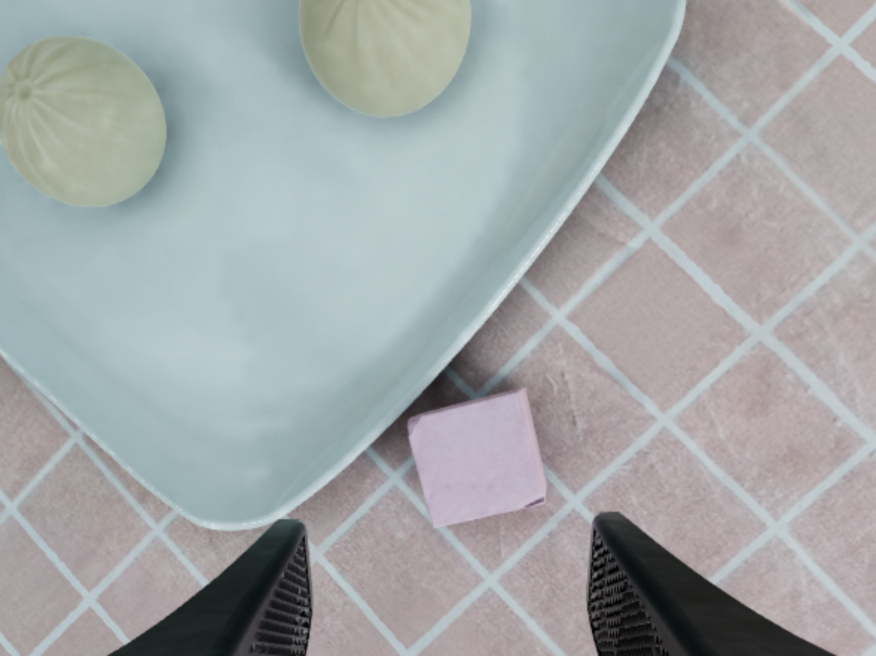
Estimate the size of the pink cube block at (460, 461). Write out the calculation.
Real size ~ 3.8 cm
Edge pixels: (418, 471), (538, 444)
Size in pixels = sqrt((538 - 418)**2 + (471 - 444)**2) = 123 px
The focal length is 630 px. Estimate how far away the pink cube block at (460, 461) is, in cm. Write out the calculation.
Depth = focal length * real size / size in pixels = 630 * 3.8 / 123 = 19.5 cm
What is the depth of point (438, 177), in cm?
20.7
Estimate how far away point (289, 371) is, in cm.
21.5
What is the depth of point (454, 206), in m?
0.206
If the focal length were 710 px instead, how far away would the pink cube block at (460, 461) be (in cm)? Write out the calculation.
Depth = focal length * real size / size in pixels = 710 * 3.8 / 123 = 21.9 cm
